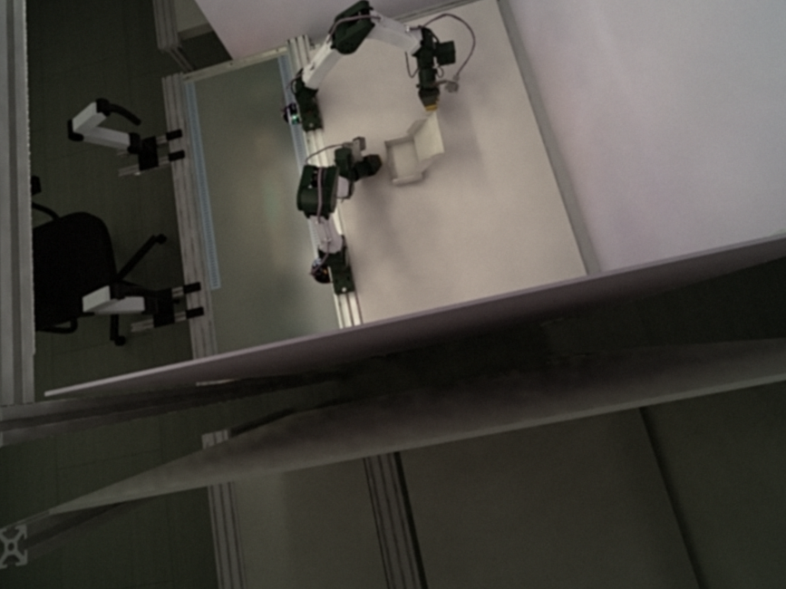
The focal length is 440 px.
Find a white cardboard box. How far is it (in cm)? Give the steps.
Location: (430, 147)
Edges: (409, 127), (420, 179)
Apparent size = √((420 - 409)² + (179 - 127)²) = 53 px
True size ≈ 17.3 cm
Distance from the camera = focal length × true size / apparent size = 440 × 17.3 / 53 = 143.6 cm
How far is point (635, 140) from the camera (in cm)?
101.8
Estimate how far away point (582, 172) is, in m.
1.324
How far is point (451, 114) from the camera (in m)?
1.526
